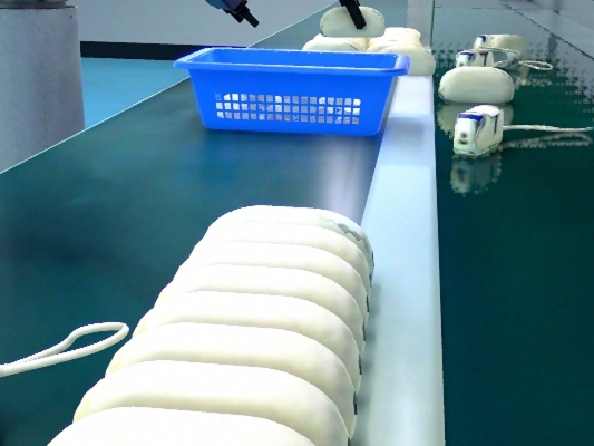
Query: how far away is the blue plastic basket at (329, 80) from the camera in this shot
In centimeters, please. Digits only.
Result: 88.3
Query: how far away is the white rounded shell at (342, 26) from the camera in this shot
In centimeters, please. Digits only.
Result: 129.4
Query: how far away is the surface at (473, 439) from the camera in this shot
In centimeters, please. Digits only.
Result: 34.5
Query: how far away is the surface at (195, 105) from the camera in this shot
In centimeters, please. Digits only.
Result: 107.1
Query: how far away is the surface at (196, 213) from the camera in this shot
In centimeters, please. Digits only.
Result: 63.1
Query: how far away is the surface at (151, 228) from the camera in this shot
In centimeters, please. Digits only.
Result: 59.6
